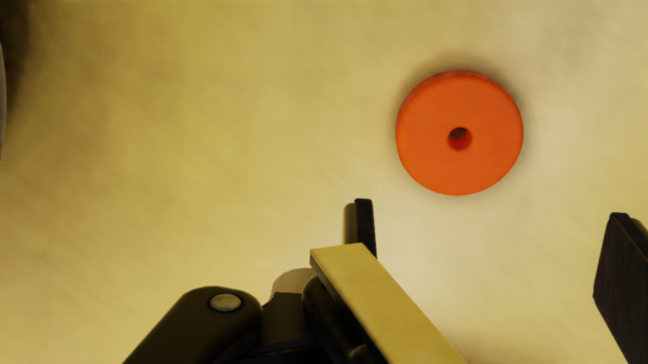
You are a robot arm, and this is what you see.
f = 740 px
I need to know which of the spot at pixel (x=180, y=328) and the orange ring disc seen at (x=469, y=97) is farther from the camera.
1. the orange ring disc seen at (x=469, y=97)
2. the spot at pixel (x=180, y=328)
1
Find the distance between the spot at pixel (x=436, y=253) and the camera.
1. 23.7 cm
2. 50.3 cm
3. 106.8 cm
1
How far is the spot at pixel (x=436, y=253) to the orange ring disc seen at (x=469, y=97)?
1. 12.6 cm
2. 8.4 cm
3. 5.6 cm
3
Assess if the spot at pixel (x=154, y=137) is at a larger distance from the camera than the spot at pixel (x=462, y=362).
1. Yes
2. No
1
What's the camera's distance to the spot at pixel (x=21, y=43)?
1. 12.6 cm
2. 21.7 cm
3. 7.3 cm
4. 4.2 cm
2
Report the depth value at the spot at pixel (x=492, y=137).
1. 14.4 cm
2. 21.0 cm
2
how far away is the spot at pixel (x=642, y=303) from the camera in this shot
1. 7.7 cm
2. 14.3 cm
2
